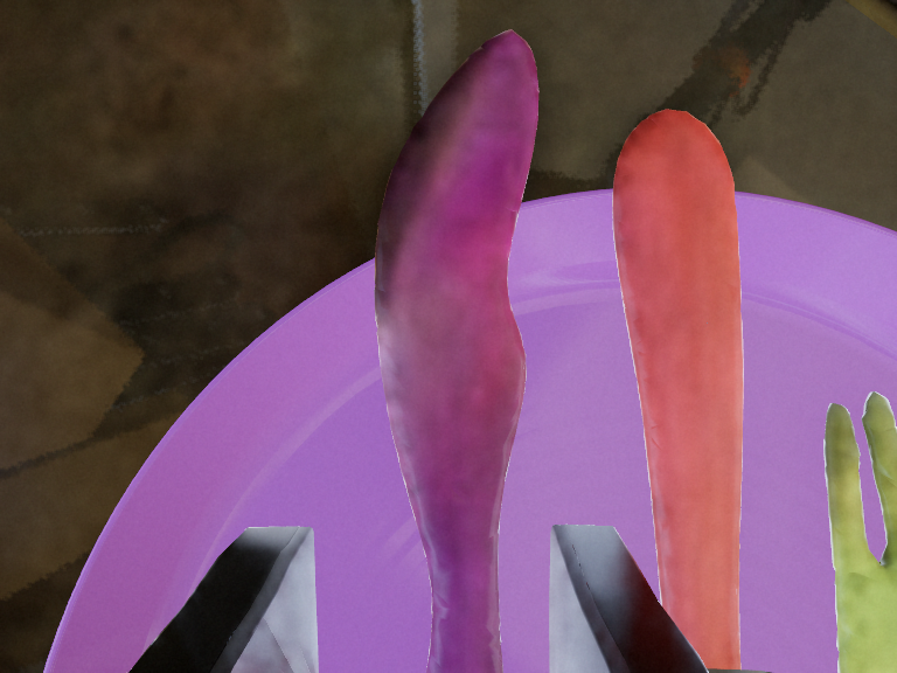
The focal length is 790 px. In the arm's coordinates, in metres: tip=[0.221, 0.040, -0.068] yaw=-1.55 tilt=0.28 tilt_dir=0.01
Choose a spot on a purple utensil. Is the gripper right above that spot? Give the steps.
Purple utensil: pixel (445, 365)
Where the gripper would land: (435, 581)
Offset right in the picture ~ 0.002 m
Offset up in the picture ~ 0.031 m
Picture right, in the arm's axes = (cos(yaw), sin(yaw)) = (cos(-1.55), sin(-1.55)) = (0.021, -1.000)
Picture up, in the arm's axes = (-sin(yaw), cos(yaw)) = (1.000, 0.021)
Move = offset right * picture right + offset up * picture up = 0.002 * (0.021, -1.000) + 0.031 * (1.000, 0.021) = (0.031, -0.001) m
Goal = tip + move = (0.221, 0.040) + (0.031, -0.001) = (0.252, 0.039) m
Length of the move = sqrt(0.031**2 + (-0.001)**2) = 0.031 m
Lined up (within 0.02 m)? 0.031 >= 0.02, so no
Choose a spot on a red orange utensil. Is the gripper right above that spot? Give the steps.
Red orange utensil: pixel (663, 296)
Where the gripper would land: (435, 581)
Offset right in the picture ~ 0.034 m
Offset up in the picture ~ 0.041 m
Picture right, in the arm's axes = (cos(yaw), sin(yaw)) = (cos(-1.55), sin(-1.55)) = (0.021, -1.000)
Picture up, in the arm's axes = (-sin(yaw), cos(yaw)) = (1.000, 0.021)
Move = offset right * picture right + offset up * picture up = 0.034 * (0.021, -1.000) + 0.041 * (1.000, 0.021) = (0.042, -0.033) m
Goal = tip + move = (0.221, 0.040) + (0.042, -0.033) = (0.263, 0.007) m
Length of the move = sqrt(0.042**2 + (-0.033)**2) = 0.053 m
Lined up (within 0.02 m)? 0.053 >= 0.02, so no
